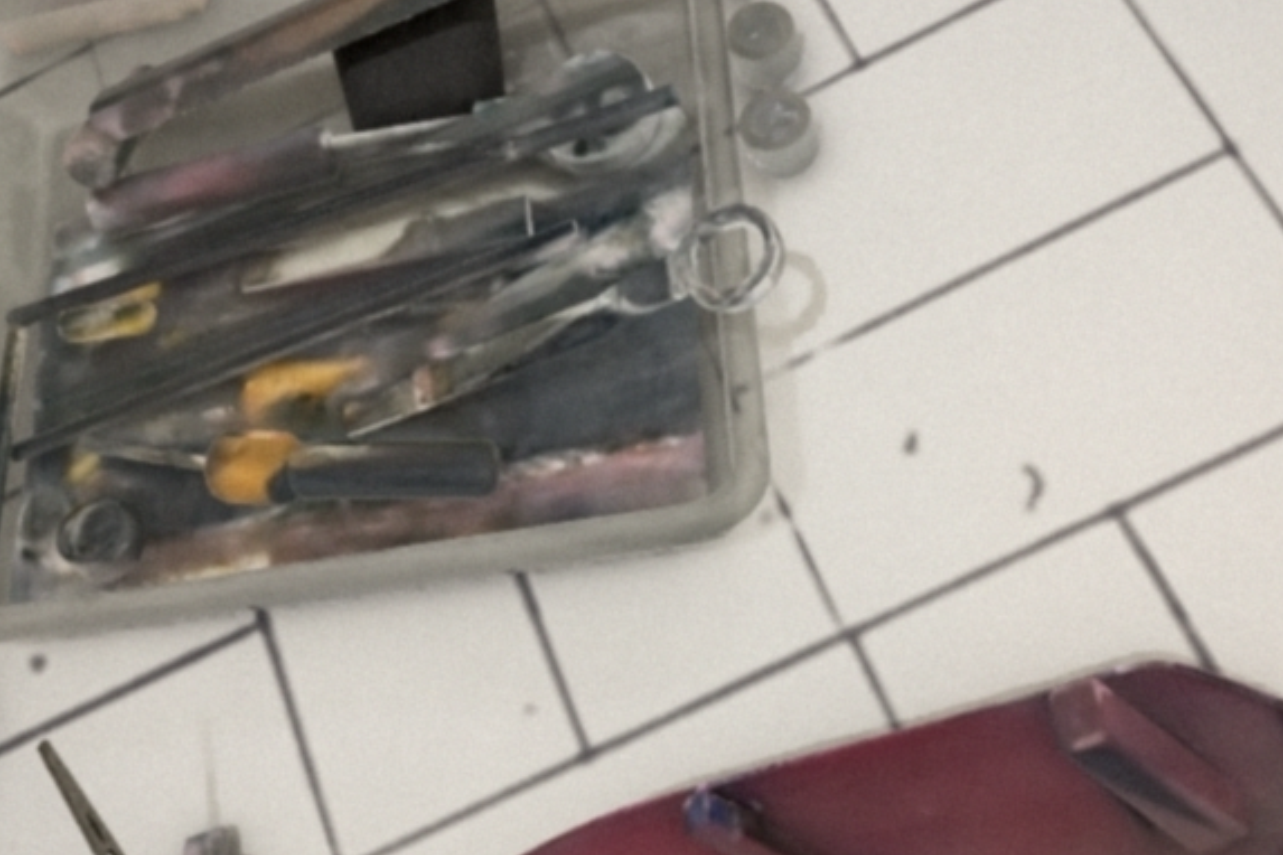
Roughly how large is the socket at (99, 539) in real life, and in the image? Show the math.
Physical size ≈ 3.3 cm
Edges: (70, 510), (130, 570)
Apparent size = √((130 - 70)² + (570 - 510)²) = 85 px
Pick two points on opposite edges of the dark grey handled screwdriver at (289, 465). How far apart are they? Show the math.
Physical size ≈ 2.6 cm
Edges: (289, 434), (289, 503)
Apparent size = 503 - 434 = 69 px
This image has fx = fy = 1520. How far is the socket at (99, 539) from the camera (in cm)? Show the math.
Distance from the camera = focal length · physical size / apparent size = 1520 · 3.3 / 85 = 59.0 cm
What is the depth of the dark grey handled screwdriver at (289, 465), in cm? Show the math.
Distance from the camera = focal length · physical size / apparent size = 1520 · 2.6 / 69 = 57.3 cm
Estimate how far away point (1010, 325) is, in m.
0.544
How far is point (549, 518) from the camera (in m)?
0.547
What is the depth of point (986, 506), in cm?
52.4
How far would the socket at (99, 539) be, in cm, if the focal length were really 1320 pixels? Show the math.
Distance from the camera = focal length · physical size / apparent size = 1320 · 3.3 / 85 = 51.2 cm
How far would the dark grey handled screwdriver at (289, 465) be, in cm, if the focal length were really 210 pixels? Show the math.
Distance from the camera = focal length · physical size / apparent size = 210 · 2.6 / 69 = 7.9 cm
